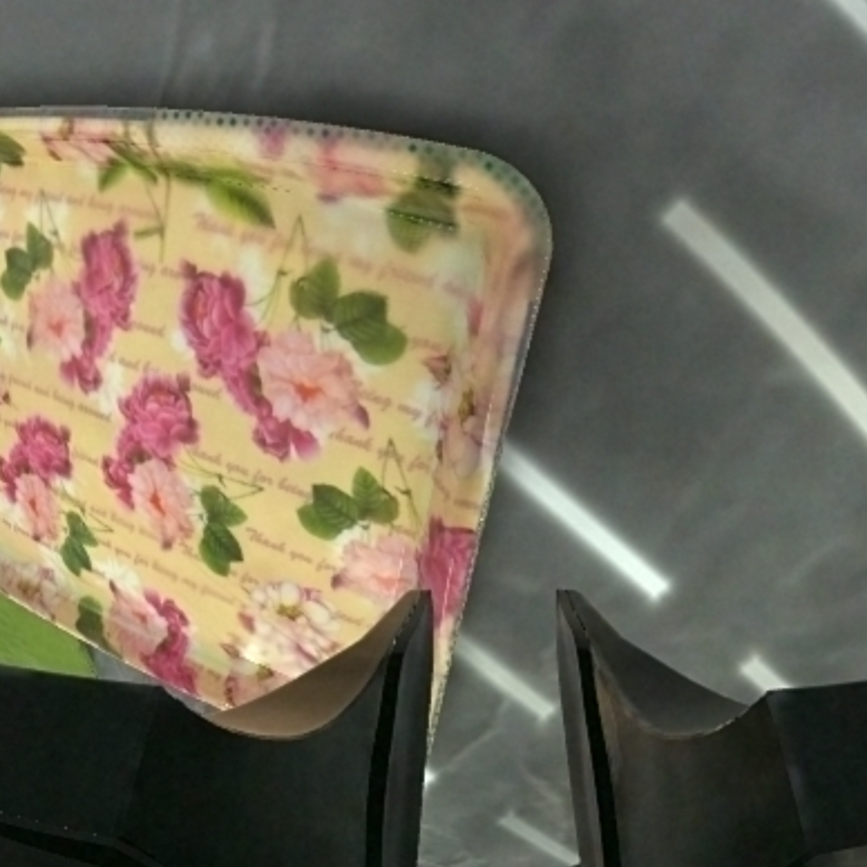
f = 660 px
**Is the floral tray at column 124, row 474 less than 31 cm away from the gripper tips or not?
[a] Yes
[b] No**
a

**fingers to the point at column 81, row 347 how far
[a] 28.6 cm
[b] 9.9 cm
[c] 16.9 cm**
c

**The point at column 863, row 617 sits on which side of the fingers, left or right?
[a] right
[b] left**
a

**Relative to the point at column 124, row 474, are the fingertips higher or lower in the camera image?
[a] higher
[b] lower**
b

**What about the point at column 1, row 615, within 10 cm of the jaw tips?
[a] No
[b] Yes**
a

